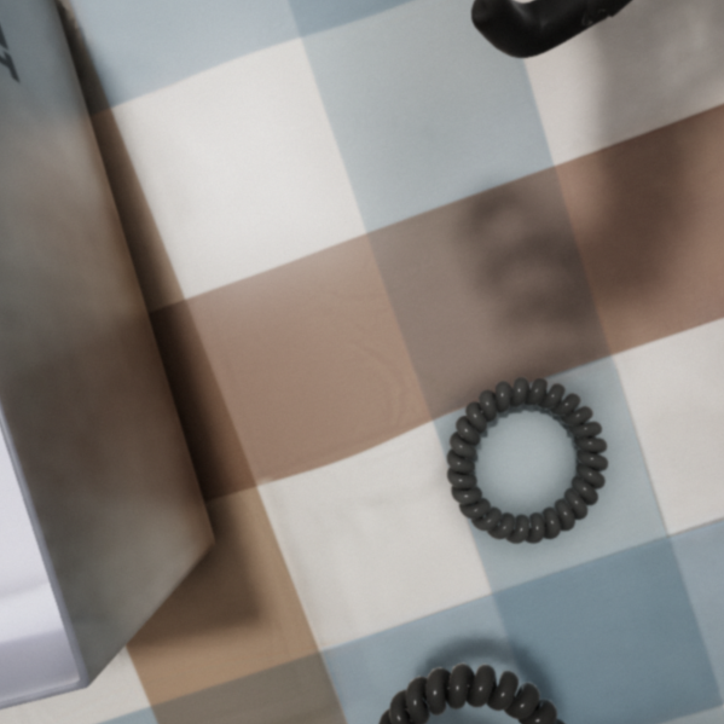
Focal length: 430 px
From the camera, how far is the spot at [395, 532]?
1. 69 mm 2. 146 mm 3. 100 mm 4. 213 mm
2

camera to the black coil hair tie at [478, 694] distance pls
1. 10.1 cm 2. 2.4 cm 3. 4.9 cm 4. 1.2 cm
1

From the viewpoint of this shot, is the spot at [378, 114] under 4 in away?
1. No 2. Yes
1

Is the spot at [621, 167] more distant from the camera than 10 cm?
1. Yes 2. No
1

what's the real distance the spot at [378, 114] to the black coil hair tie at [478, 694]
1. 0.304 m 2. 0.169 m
2

